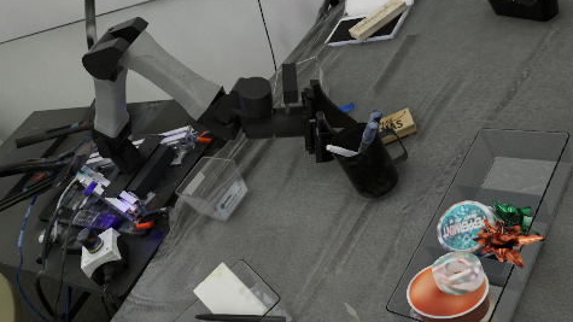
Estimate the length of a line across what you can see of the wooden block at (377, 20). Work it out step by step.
Real size ≈ 13.9 cm
Edge pixels: (354, 37), (403, 1)
Size in pixels = √((403 − 354)² + (37 − 1)²) = 61 px
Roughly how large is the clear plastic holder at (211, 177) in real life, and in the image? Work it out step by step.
Real size ≈ 12.1 cm
Edge pixels: (193, 167), (238, 204)
Size in pixels = √((238 − 193)² + (204 − 167)²) = 58 px
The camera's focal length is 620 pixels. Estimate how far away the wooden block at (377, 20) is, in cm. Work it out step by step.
Distance = focal length × real size / size in pixels = 620 × 13.9 / 61 = 141.3 cm
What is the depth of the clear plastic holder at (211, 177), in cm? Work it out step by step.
Distance = focal length × real size / size in pixels = 620 × 12.1 / 58 = 129.3 cm
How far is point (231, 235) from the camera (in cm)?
115.5
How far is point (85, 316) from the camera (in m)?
2.434
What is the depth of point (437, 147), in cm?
104.4
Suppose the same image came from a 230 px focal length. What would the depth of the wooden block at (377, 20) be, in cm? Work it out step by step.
Distance = focal length × real size / size in pixels = 230 × 13.9 / 61 = 52.4 cm
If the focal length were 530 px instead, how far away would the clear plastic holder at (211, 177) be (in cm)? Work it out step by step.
Distance = focal length × real size / size in pixels = 530 × 12.1 / 58 = 110.6 cm
